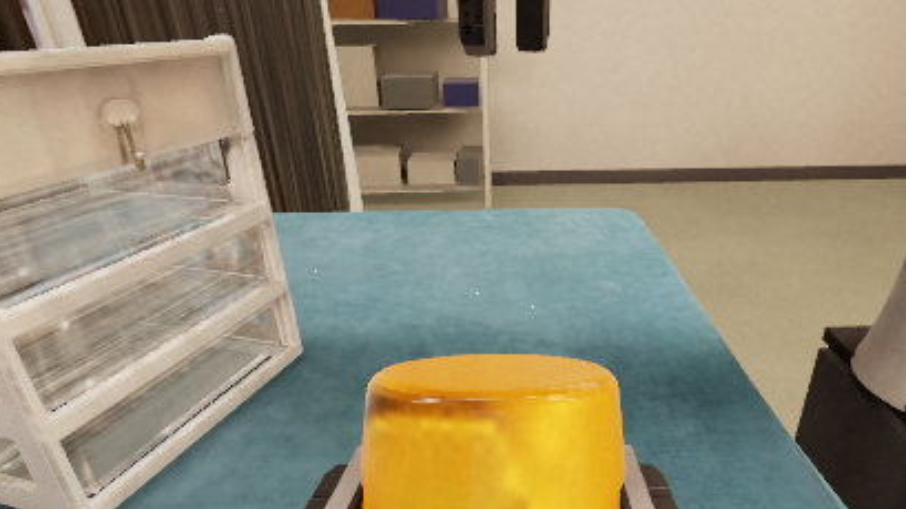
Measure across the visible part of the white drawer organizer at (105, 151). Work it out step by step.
Real span ≈ 26.5 cm
Edge pixels: (127, 44), (127, 497)
Span in pixels = 497 - 44 = 453 px
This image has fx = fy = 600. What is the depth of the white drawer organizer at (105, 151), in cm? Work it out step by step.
Depth = focal length * real span / span in pixels = 600 * 26.5 / 453 = 35.1 cm
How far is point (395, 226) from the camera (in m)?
0.83
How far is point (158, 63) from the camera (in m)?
0.36
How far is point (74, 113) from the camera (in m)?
0.32
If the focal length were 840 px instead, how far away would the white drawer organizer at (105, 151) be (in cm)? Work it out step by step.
Depth = focal length * real span / span in pixels = 840 * 26.5 / 453 = 49.1 cm
